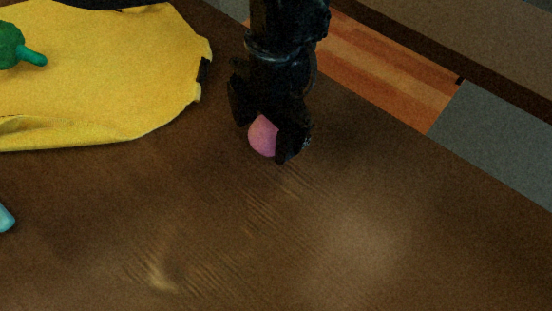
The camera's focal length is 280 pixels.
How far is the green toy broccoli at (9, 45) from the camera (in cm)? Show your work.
Physical size ≈ 4.8 cm
Edges: (9, 21), (9, 68)
Size in the image = 68 − 21 = 47 px
Distance from the camera = focal length × physical size / size in the image = 280 × 4.8 / 47 = 28.6 cm
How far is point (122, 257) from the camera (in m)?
0.23
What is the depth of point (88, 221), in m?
0.25
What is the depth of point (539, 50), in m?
0.22
